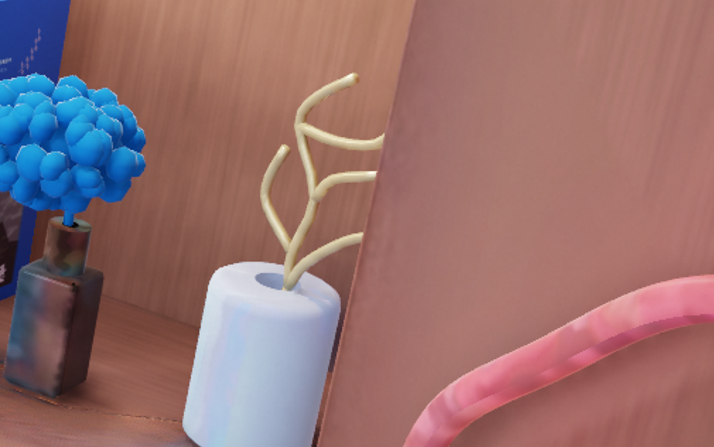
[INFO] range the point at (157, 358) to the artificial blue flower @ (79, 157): 0.222 meters
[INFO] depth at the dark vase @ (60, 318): 1.172 meters
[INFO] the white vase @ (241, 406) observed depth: 1.146 meters
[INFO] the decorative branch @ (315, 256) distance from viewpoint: 1.136 meters
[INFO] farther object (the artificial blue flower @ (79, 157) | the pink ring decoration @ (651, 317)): the artificial blue flower
